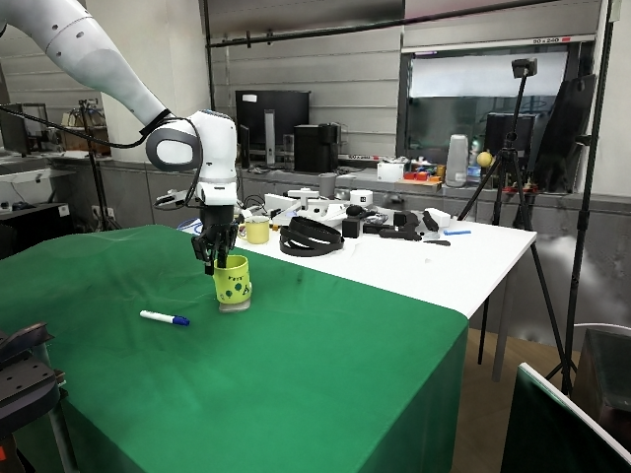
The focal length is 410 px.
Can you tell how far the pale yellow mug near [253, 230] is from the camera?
The distance between the lens and the pale yellow mug near [253, 230] is 1.5 meters.
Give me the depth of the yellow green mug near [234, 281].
The z-distance from the camera to the yellow green mug near [234, 281] is 1.0 meters.
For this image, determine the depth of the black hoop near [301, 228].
The z-distance from the camera to the black hoop near [301, 228] is 1.4 meters.
